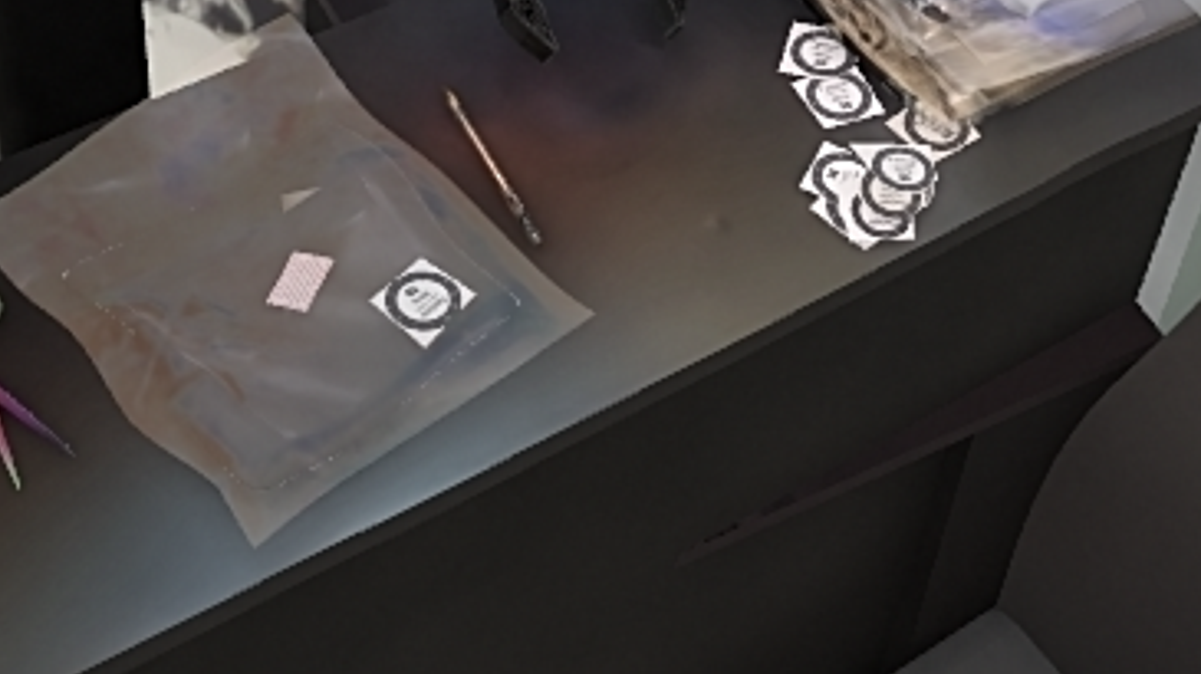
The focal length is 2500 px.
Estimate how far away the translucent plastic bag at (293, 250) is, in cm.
180.6
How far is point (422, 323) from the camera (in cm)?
168.8
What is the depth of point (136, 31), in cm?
234.7
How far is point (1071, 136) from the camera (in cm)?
194.0
